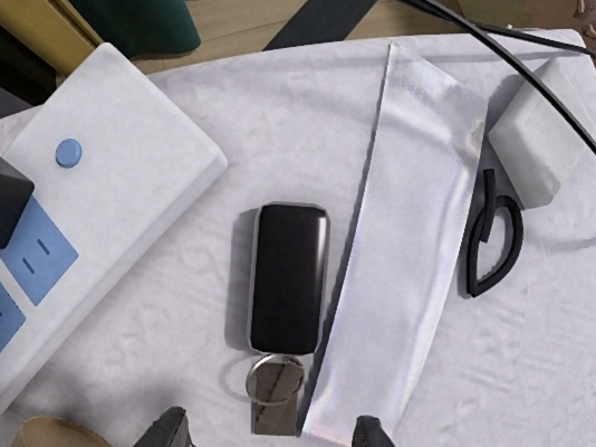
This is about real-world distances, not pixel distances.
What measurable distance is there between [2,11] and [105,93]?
477 millimetres

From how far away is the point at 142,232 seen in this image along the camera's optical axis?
140mm

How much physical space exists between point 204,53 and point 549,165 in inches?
37.42

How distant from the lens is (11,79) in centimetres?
66.9

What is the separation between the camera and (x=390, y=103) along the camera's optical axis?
0.558 feet

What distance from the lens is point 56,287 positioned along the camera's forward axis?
13.5 cm

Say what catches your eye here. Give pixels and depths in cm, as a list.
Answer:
- white strip (391, 333): 16.2 cm
- black car key (287, 225): 15.1 cm

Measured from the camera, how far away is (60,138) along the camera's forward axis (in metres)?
0.139

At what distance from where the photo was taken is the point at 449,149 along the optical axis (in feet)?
0.551

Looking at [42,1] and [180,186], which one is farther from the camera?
[42,1]

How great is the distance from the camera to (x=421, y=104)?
0.170 m

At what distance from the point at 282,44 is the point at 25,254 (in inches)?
35.95

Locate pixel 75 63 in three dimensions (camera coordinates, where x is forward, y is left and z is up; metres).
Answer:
(0.598, 0.390, 0.288)

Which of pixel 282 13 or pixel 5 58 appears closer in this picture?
pixel 5 58

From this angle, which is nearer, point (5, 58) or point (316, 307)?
point (316, 307)

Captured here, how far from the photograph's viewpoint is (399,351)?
0.532 ft

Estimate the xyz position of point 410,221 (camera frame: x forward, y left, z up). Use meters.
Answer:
(0.166, -0.047, 0.001)

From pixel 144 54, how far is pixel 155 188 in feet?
3.173
